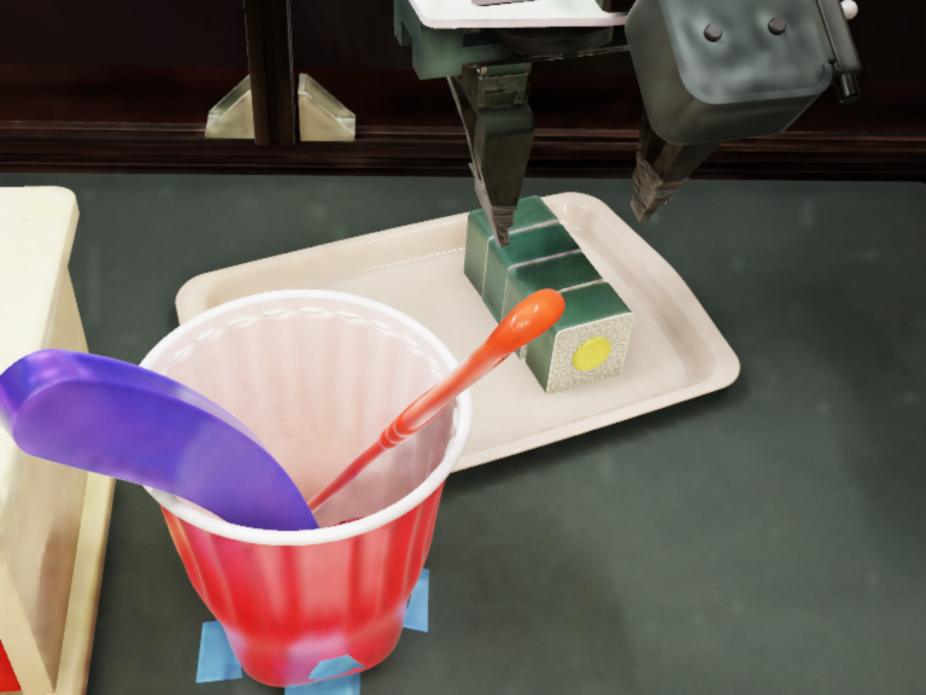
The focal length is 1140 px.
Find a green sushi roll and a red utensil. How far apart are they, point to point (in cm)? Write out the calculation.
Green sushi roll: pixel (515, 255), depth ~ 49.8 cm
Red utensil: pixel (515, 331), depth ~ 24.3 cm
Offset in the image plane ~ 3.9 cm
Depth offset = 49.8 - 24.3 = 25.5 cm
Distance = sqrt(offset in the image plane**2 + depth offset**2) = sqrt(3.9**2 + 25.5**2) = 25.8 cm
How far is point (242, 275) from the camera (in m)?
0.522
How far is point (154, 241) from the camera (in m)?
0.553
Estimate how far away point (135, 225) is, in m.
0.562
